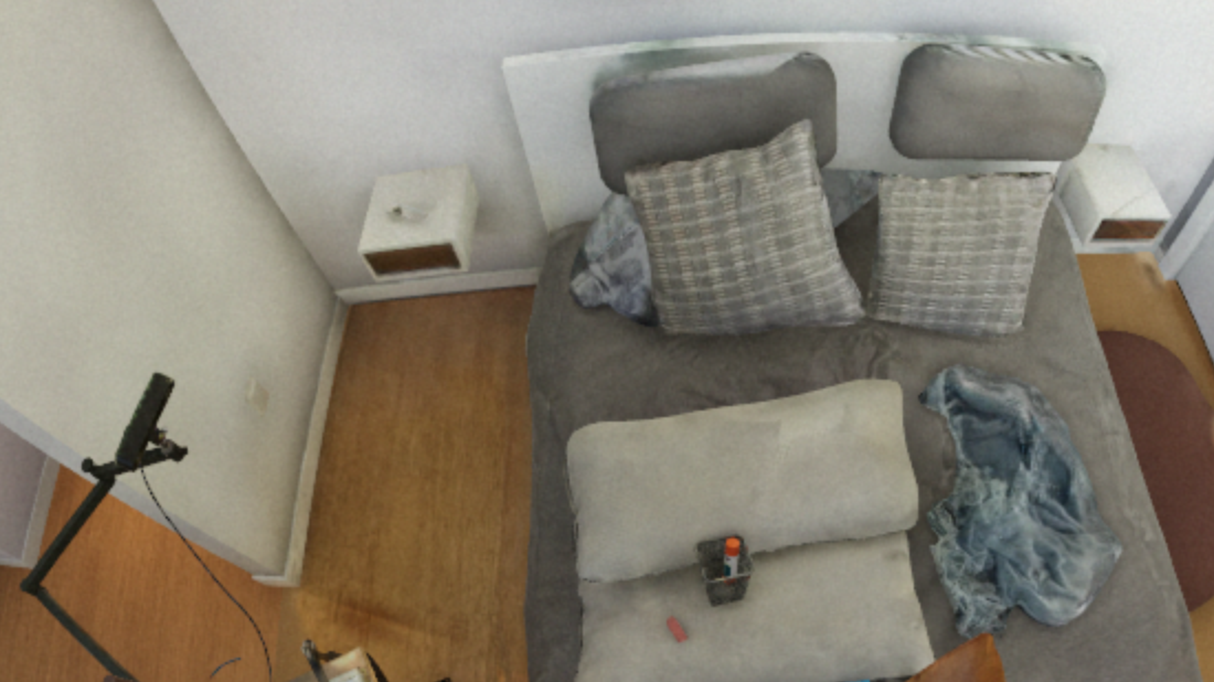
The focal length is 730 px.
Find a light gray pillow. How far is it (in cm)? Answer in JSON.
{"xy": [806, 641], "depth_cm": 133.0}
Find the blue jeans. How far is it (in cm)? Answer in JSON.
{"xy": [1014, 526], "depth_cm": 149.9}
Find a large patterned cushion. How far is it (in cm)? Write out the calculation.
Location: (760, 210)
Opposite edges: (651, 271), (831, 221)
Size in pixels = √((831 − 651)² + (271 − 221)²) = 187 px
Actual size ≈ 45.6 cm
Depth = focal length × actual size ÷ size in pixels = 730 × 45.6 ÷ 187 = 178.0 cm
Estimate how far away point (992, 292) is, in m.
1.771
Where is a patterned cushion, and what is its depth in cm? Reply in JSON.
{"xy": [974, 232], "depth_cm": 170.8}
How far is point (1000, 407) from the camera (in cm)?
168.1
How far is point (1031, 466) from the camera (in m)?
1.585
